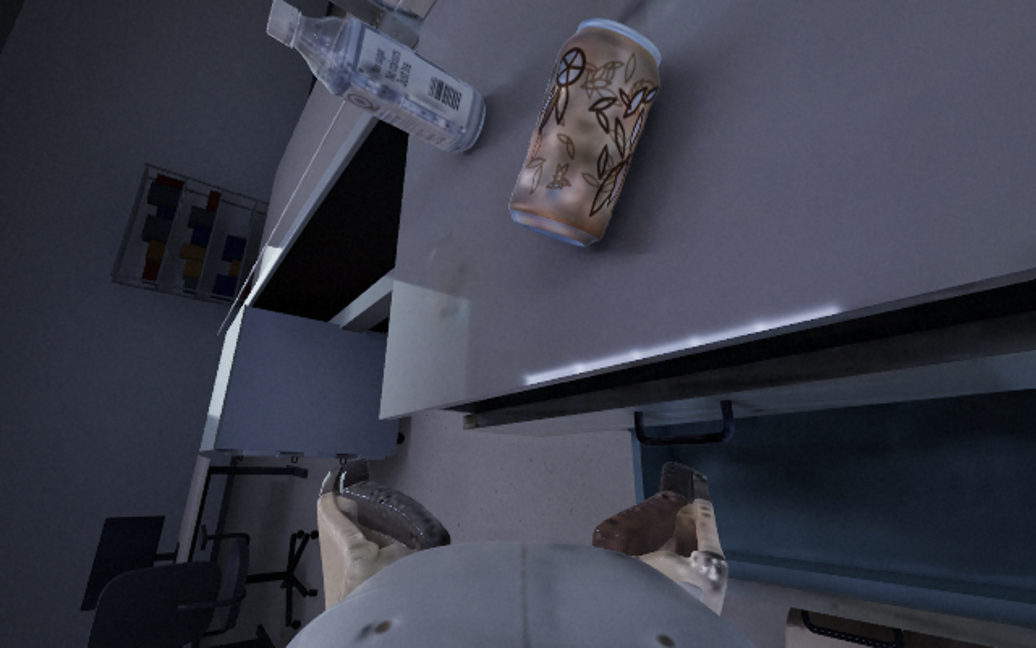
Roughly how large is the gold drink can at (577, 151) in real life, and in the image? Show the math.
Physical size ≈ 12.0 cm
Edges: (546, 236), (625, 26)
Apparent size = √((625 − 546)² + (236 − 26)²) = 224 px
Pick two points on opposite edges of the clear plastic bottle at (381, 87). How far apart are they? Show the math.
Physical size ≈ 6.8 cm
Edges: (369, 113), (403, 45)
Apparent size = √((403 − 369)² + (113 − 45)²) = 76 px
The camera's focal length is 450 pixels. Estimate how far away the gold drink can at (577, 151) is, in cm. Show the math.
Distance from the camera = focal length × physical size / apparent size = 450 × 12.0 / 224 = 24.1 cm
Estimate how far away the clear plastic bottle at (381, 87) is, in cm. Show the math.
Distance from the camera = focal length × physical size / apparent size = 450 × 6.8 / 76 = 40.3 cm
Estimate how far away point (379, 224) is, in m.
1.635
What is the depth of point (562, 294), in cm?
31.4
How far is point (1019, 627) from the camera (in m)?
0.373
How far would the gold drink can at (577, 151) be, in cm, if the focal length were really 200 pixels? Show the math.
Distance from the camera = focal length × physical size / apparent size = 200 × 12.0 / 224 = 10.7 cm
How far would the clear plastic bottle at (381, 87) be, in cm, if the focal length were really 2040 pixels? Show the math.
Distance from the camera = focal length × physical size / apparent size = 2040 × 6.8 / 76 = 182.5 cm
